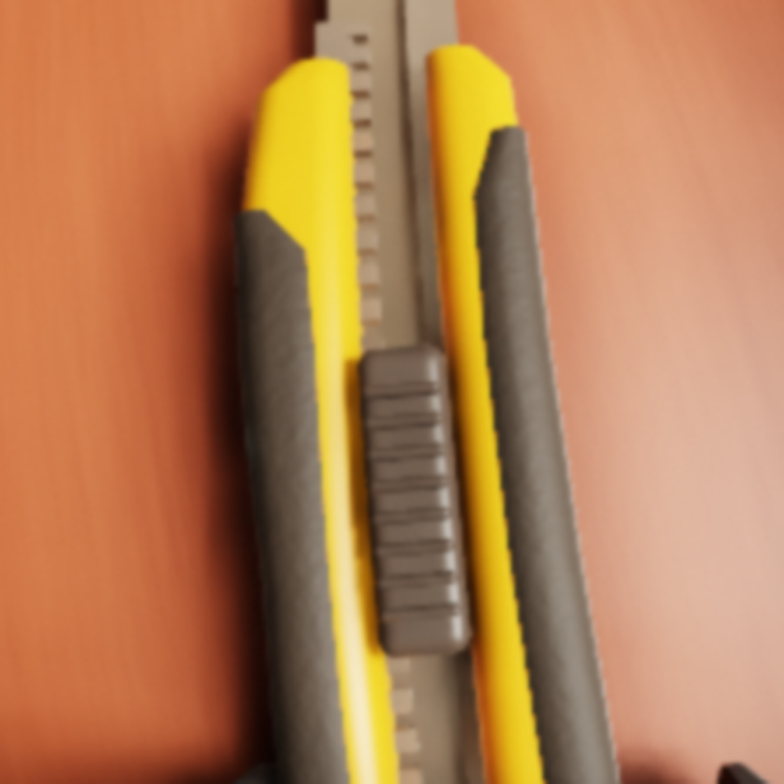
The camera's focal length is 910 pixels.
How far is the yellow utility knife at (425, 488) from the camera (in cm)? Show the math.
Physical span ~ 3.5 cm
Edge pixels: (252, 502), (570, 478)
Apparent span = sqrt((570 - 252)**2 + (502 - 478)**2) = 319 px
Distance = focal length * physical span / apparent span = 910 * 3.5 / 319 = 10.0 cm
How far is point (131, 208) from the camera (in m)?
0.12
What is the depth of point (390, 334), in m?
0.11
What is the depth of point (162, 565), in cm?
11.3
